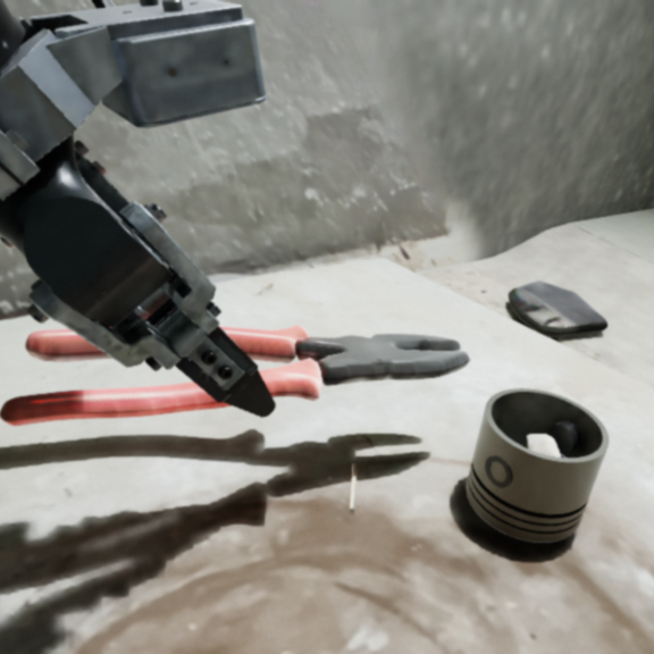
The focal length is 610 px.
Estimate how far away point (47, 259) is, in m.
0.15
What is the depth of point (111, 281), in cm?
16.0
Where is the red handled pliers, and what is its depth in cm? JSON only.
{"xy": [334, 369], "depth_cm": 28.7}
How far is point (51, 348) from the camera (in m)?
0.28
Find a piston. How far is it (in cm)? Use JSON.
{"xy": [499, 485], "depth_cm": 29.2}
